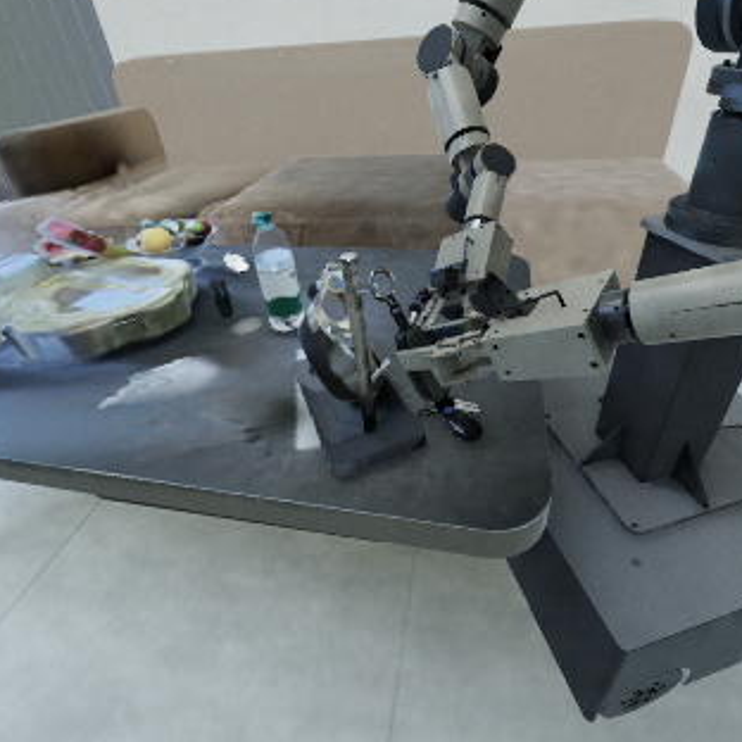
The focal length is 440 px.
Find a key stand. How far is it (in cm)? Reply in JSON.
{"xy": [357, 410], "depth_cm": 62.9}
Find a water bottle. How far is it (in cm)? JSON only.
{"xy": [269, 246], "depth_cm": 75.5}
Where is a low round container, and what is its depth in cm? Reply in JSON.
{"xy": [65, 348], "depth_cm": 79.3}
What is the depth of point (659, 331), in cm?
27.8
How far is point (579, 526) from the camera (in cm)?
66.5
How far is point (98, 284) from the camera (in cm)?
90.6
